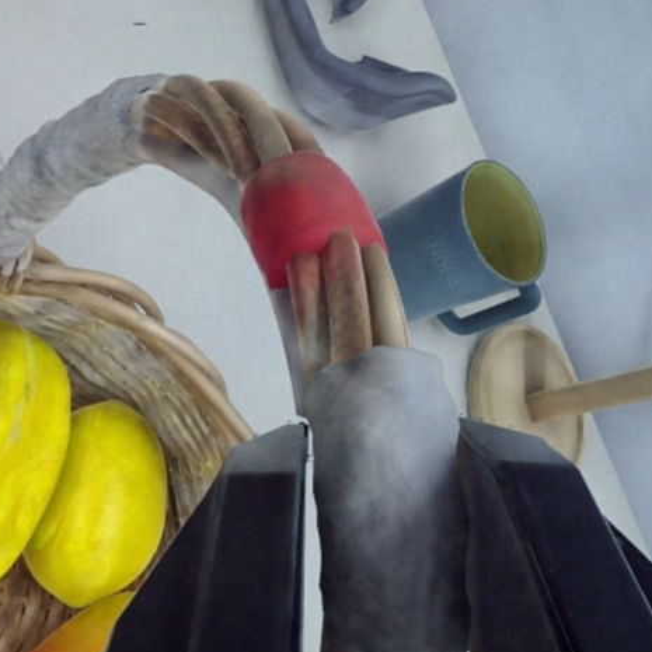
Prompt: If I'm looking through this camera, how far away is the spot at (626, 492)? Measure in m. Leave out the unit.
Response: 0.637

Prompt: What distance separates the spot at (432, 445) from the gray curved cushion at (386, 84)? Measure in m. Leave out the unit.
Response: 0.409

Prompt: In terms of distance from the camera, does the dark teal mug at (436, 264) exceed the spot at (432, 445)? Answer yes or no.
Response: Yes

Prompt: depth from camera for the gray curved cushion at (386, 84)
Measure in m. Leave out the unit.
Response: 0.453

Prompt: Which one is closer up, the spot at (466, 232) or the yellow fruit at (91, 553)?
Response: yellow fruit at (91, 553)

